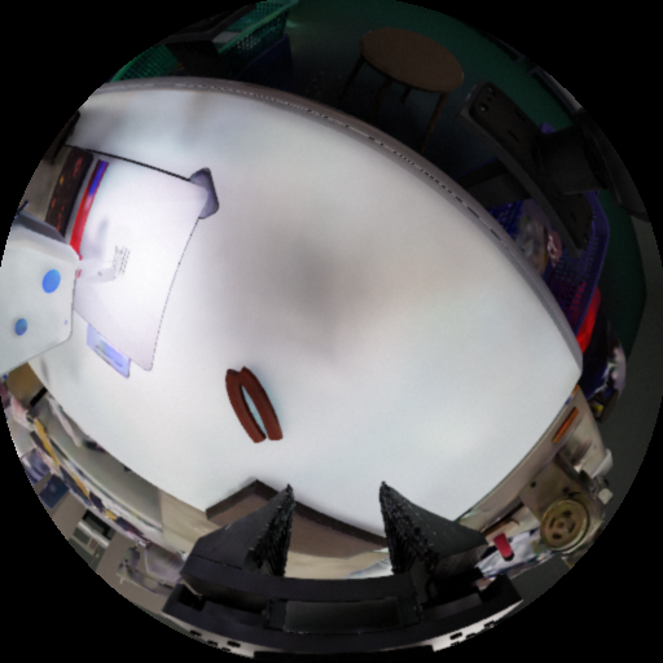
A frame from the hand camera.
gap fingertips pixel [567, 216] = 12.6 inches
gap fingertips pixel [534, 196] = 12.0 inches
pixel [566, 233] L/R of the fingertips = right
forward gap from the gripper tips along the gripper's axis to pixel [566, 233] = 1.5 inches
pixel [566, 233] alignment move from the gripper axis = 9.8 inches to the right, 7.9 inches up
